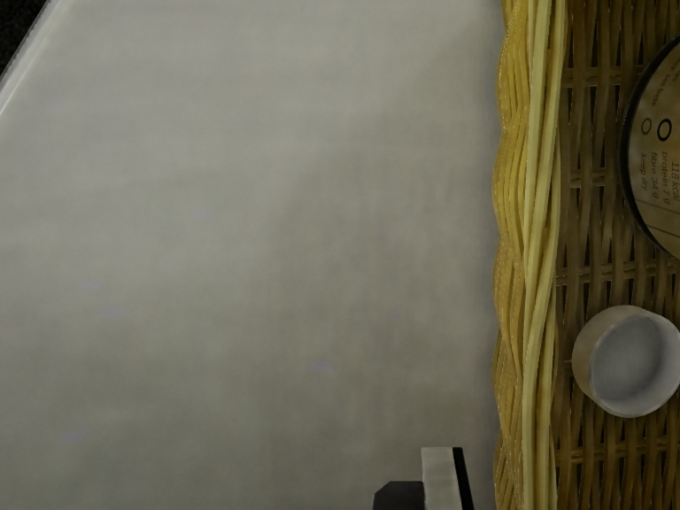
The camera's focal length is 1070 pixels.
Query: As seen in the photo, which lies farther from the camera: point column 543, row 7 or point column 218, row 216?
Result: point column 218, row 216
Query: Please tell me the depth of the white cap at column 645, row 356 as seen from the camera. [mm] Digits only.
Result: 304
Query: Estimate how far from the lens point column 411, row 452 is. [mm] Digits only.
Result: 300
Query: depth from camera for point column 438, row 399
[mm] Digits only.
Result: 299
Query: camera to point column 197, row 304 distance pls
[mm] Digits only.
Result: 274
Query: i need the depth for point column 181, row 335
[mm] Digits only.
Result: 275
